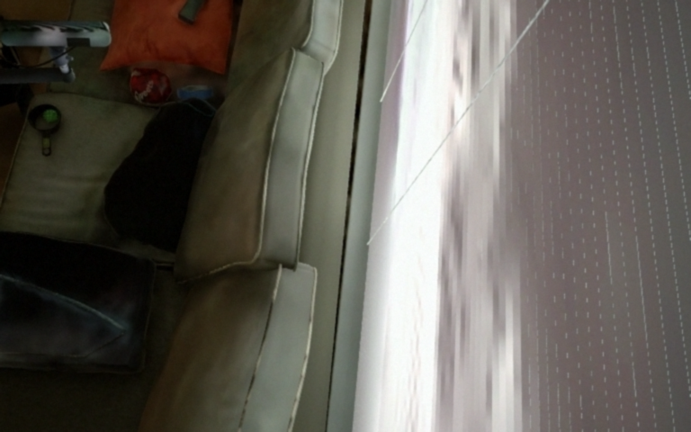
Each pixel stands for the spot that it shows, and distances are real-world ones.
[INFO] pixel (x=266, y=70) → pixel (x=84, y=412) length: 3.2 feet
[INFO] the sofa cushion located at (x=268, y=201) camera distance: 4.1 feet
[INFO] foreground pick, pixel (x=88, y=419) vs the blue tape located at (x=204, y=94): Pixel (x=88, y=419)
